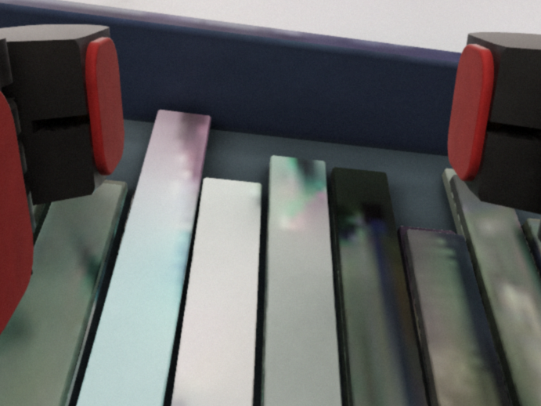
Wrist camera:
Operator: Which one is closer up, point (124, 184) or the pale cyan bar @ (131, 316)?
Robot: The pale cyan bar @ (131, 316), by the look of it.
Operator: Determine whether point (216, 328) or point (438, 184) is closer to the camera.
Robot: point (216, 328)
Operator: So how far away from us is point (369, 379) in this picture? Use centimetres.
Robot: I'd say 17.3 centimeters.
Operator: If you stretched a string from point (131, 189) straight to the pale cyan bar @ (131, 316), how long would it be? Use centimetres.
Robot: About 6.7 centimeters, straight-line.
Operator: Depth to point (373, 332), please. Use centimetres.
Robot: About 18.5 centimeters.
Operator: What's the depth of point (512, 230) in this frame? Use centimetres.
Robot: Maybe 22.5 centimeters.
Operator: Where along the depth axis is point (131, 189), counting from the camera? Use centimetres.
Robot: Approximately 22.7 centimeters.
